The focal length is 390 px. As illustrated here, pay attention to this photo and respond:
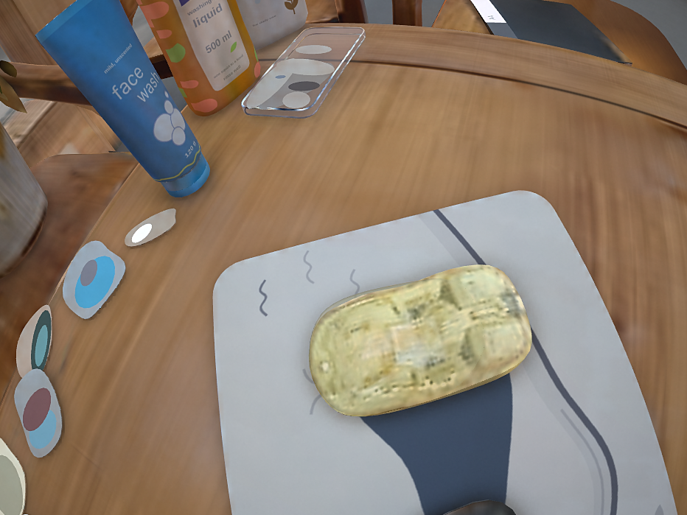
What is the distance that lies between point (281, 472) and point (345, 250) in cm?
12.4

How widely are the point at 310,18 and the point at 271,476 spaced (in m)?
0.871

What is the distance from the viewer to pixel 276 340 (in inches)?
7.90

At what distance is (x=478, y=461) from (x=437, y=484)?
0.021m

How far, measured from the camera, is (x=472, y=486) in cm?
14.7

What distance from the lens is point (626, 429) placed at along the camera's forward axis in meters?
0.143

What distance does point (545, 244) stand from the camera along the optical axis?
0.203m

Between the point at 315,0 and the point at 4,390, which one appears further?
the point at 315,0

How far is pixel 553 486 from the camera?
0.139 m

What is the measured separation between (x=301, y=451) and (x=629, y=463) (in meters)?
0.160

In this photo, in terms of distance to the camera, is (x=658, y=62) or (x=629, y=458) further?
(x=658, y=62)

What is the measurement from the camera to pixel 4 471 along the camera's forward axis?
0.174 meters

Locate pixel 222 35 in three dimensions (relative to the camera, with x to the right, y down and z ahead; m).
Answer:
(-0.101, -0.186, 0.282)

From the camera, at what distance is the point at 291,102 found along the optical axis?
29.7 cm

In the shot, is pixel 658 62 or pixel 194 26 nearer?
pixel 194 26

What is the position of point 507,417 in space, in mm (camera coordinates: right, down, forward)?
(76, 74, 161)

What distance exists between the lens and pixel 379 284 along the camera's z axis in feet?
0.683
